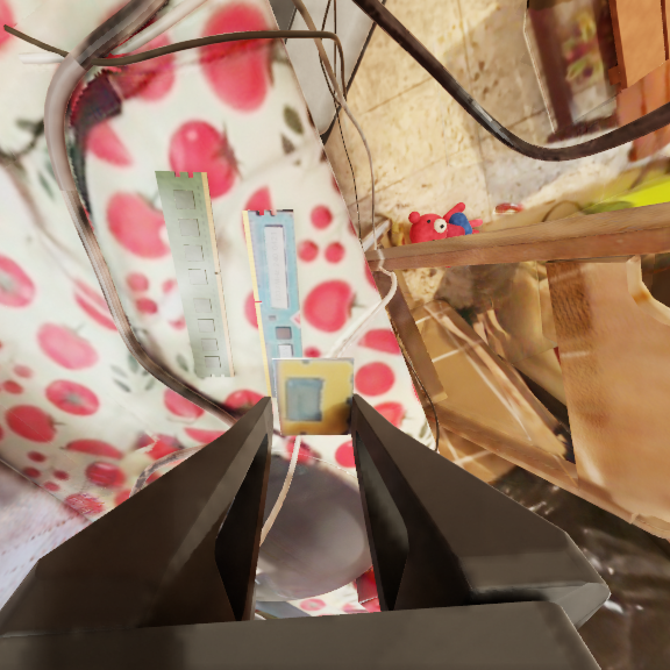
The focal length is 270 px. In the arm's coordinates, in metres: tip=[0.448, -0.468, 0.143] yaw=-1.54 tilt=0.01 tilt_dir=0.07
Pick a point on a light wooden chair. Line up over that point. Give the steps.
Light wooden chair: at (639, 471)
Going straight down, the gripper lands at: (310, 326)
Offset right in the picture ≈ 0.360 m
Offset up in the picture ≈ -0.189 m
Picture right, in the arm's axes = (cos(yaw), sin(yaw)) = (cos(-1.54), sin(-1.54)) = (0.031, -1.000)
Picture up, in the arm's axes = (-sin(yaw), cos(yaw)) = (1.000, 0.031)
Move = offset right · picture right + offset up · picture up = 0.360 · (0.031, -1.000) + (-0.189) · (1.000, 0.031) = (-0.178, -0.366) m
New position = tip + move = (0.448, -0.468) + (-0.178, -0.366) = (0.270, -0.834) m
Distance to move = √((-0.178)² + (-0.366)²) = 0.407 m
Lined up before the move (within 0.02 m)? 0.407 ≥ 0.02, so no
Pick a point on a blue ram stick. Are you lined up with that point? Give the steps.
Blue ram stick: at (275, 230)
Going straight down, the gripper lands at: (310, 326)
Offset right in the picture ≈ -0.019 m
Offset up in the picture ≈ 0.064 m
Picture right, in the arm's axes = (cos(yaw), sin(yaw)) = (cos(-1.54), sin(-1.54)) = (0.031, -1.000)
Picture up, in the arm's axes = (-sin(yaw), cos(yaw)) = (1.000, 0.031)
Move = offset right · picture right + offset up · picture up = -0.019 · (0.031, -1.000) + 0.064 · (1.000, 0.031) = (0.063, 0.021) m
New position = tip + move = (0.448, -0.468) + (0.063, 0.021) = (0.511, -0.447) m
Distance to move = √(0.063² + 0.021²) = 0.066 m
Lined up (within 0.02 m)? 0.066 ≥ 0.02, so no
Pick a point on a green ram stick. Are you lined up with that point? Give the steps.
Green ram stick: at (198, 286)
Going straight down, the gripper lands at: (310, 326)
Offset right in the picture ≈ -0.070 m
Offset up in the picture ≈ 0.031 m
Picture right, in the arm's axes = (cos(yaw), sin(yaw)) = (cos(-1.54), sin(-1.54)) = (0.031, -1.000)
Picture up, in the arm's axes = (-sin(yaw), cos(yaw)) = (1.000, 0.031)
Move = offset right · picture right + offset up · picture up = -0.070 · (0.031, -1.000) + 0.031 · (1.000, 0.031) = (0.029, 0.071) m
New position = tip + move = (0.448, -0.468) + (0.029, 0.071) = (0.477, -0.397) m
Distance to move = √(0.029² + 0.071²) = 0.077 m
Lined up (within 0.02 m)? 0.077 ≥ 0.02, so no
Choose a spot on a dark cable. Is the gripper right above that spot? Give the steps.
Dark cable: at (58, 86)
Going straight down, the gripper lands at: (310, 326)
Offset right in the picture ≈ -0.111 m
Offset up in the picture ≈ 0.125 m
Picture right, in the arm's axes = (cos(yaw), sin(yaw)) = (cos(-1.54), sin(-1.54)) = (0.031, -1.000)
Picture up, in the arm's axes = (-sin(yaw), cos(yaw)) = (1.000, 0.031)
Move = offset right · picture right + offset up · picture up = -0.111 · (0.031, -1.000) + 0.125 · (1.000, 0.031) = (0.122, 0.115) m
New position = tip + move = (0.448, -0.468) + (0.122, 0.115) = (0.570, -0.353) m
Distance to move = √(0.122² + 0.115²) = 0.168 m
Lined up (within 0.02 m)? 0.168 ≥ 0.02, so no
